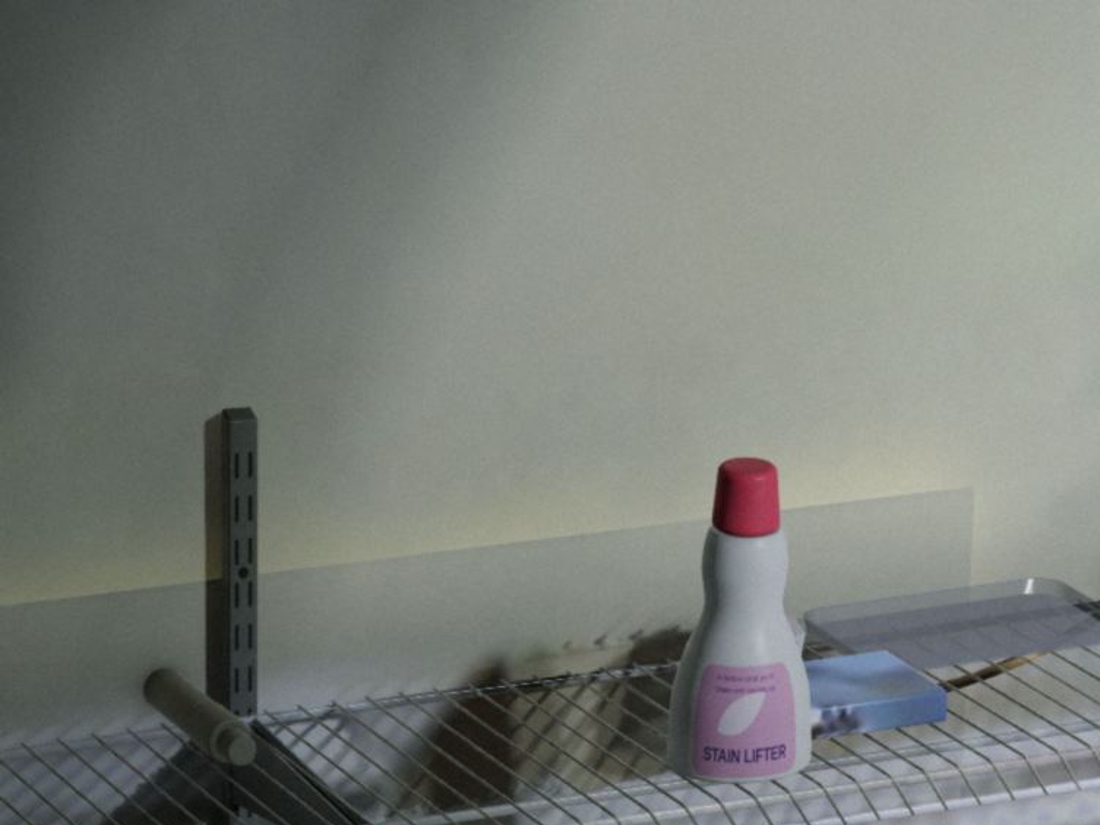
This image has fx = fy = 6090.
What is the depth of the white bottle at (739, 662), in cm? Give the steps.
Actual span ~ 22.3 cm
Endpoints: (739, 458), (739, 783)
Apparent span = 783 - 458 = 325 px
Distance = focal length * actual span / apparent span = 6090 * 22.3 / 325 = 417.9 cm
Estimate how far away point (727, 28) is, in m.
4.313
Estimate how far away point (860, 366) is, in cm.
444.8
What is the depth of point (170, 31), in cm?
412.8
